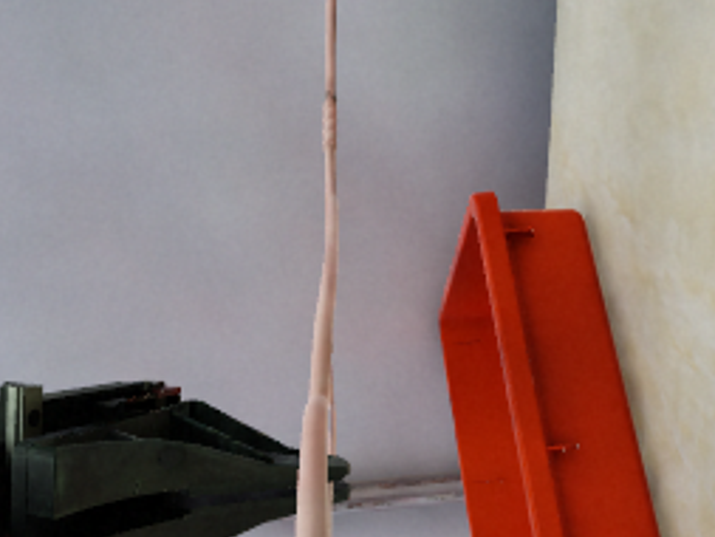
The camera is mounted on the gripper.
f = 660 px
Could you check which is nearer to the camera, the point at x=182, y=504 or the point at x=35, y=46? The point at x=182, y=504
the depth at the point at x=122, y=261 (inches)? 26.7 inches
Given the point at x=642, y=498 and the point at x=202, y=515, return the one farther from the camera. The point at x=642, y=498
I'd like to know which is nearer the camera: the point at x=120, y=447 or the point at x=623, y=351. The point at x=120, y=447
